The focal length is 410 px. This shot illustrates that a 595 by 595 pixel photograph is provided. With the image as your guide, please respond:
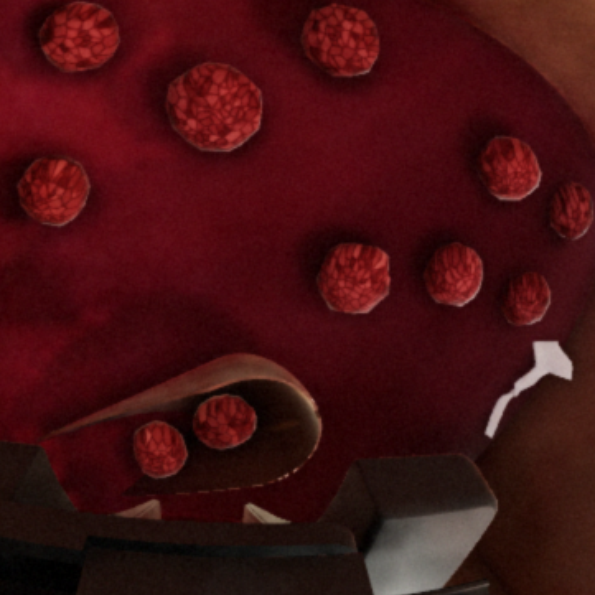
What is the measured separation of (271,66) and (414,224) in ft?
0.277

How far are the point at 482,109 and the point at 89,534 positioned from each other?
179 mm

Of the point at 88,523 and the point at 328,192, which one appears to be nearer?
the point at 88,523

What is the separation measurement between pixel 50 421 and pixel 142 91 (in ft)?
0.498

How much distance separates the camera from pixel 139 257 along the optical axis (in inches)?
5.96

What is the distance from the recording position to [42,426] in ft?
0.530

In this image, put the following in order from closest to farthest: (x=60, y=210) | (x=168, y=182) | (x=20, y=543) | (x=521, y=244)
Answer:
(x=20, y=543)
(x=60, y=210)
(x=168, y=182)
(x=521, y=244)

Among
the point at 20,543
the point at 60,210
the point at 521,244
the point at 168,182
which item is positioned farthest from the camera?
the point at 521,244

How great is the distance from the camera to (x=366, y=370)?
21.0cm

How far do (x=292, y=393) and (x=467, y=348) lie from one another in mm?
103

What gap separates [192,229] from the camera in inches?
5.98

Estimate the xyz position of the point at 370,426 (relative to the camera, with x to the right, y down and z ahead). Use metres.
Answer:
(0.043, 0.071, 0.225)

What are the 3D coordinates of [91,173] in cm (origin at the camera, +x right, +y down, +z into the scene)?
(-7.2, -4.7, 13.1)

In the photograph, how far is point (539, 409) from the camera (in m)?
0.247

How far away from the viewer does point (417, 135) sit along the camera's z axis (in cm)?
14.9

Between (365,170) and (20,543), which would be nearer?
(20,543)

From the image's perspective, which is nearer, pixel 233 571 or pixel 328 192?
pixel 233 571

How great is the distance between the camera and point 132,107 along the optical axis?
12.6cm

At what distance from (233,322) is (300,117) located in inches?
3.57

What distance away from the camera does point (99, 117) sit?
0.407ft

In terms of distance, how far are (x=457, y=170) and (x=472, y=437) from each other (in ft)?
0.600

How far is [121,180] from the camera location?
136 mm

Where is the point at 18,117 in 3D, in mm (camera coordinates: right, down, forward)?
(-94, -69, 114)
